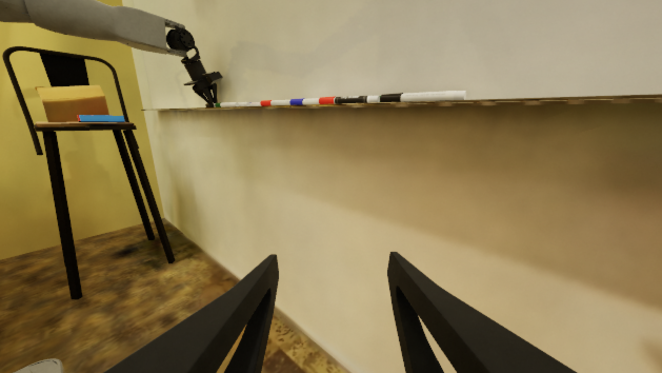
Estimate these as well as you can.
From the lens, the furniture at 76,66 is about 119 centimetres away.
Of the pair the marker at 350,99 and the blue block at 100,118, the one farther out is the blue block.
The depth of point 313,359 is 80 centimetres.
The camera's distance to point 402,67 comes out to 45 centimetres.
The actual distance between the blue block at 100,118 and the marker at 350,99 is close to 121 centimetres.
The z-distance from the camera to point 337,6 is 51 centimetres.
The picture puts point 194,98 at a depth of 106 centimetres.
